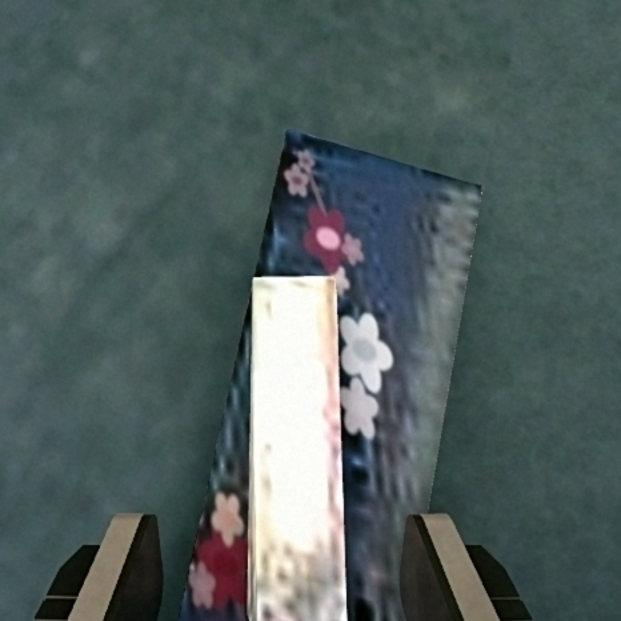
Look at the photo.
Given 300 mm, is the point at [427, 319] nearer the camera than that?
Yes.

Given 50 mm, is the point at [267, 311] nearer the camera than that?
No.

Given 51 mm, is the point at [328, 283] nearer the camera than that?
No.

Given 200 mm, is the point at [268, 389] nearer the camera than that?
Yes.

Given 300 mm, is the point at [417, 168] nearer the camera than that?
Yes.

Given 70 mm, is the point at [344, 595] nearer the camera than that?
No.

